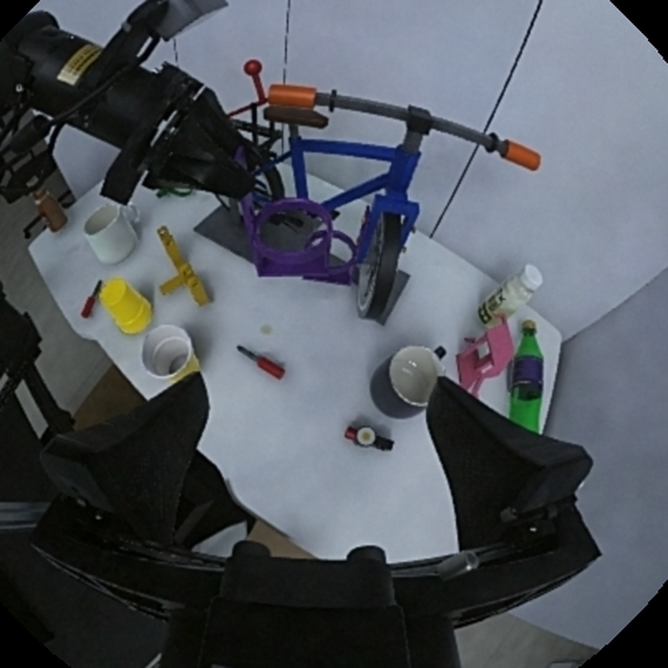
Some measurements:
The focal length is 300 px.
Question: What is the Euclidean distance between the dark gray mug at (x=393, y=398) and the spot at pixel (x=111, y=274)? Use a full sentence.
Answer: Going straight from the dark gray mug at (x=393, y=398) to the spot at pixel (x=111, y=274) covers 545 mm.

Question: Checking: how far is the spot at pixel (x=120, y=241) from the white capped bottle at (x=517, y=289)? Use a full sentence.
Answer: The straight-line distance between the spot at pixel (x=120, y=241) and the white capped bottle at (x=517, y=289) is 697 mm.

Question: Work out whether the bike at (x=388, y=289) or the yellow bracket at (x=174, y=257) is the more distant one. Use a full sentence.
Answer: Between the bike at (x=388, y=289) and the yellow bracket at (x=174, y=257), the one lying at greater depth is the yellow bracket.

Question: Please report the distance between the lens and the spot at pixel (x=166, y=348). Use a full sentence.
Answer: The distance between the lens and the spot at pixel (x=166, y=348) is 374 mm.

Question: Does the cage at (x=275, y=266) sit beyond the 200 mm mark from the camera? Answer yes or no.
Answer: Yes.

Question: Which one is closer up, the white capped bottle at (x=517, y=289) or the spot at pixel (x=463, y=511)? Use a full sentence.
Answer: In the depth comparison of the white capped bottle at (x=517, y=289) and the spot at pixel (x=463, y=511), the closer one is the spot at pixel (x=463, y=511).

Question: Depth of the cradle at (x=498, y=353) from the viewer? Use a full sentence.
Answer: In camera coordinates, the cradle at (x=498, y=353) has a depth of 372 mm.

